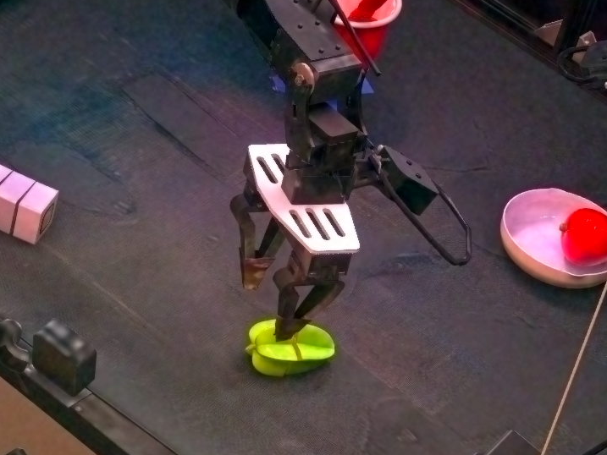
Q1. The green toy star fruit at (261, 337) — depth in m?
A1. 2.18

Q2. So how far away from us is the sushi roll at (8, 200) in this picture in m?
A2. 2.25

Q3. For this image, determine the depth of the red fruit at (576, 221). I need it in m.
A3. 2.38

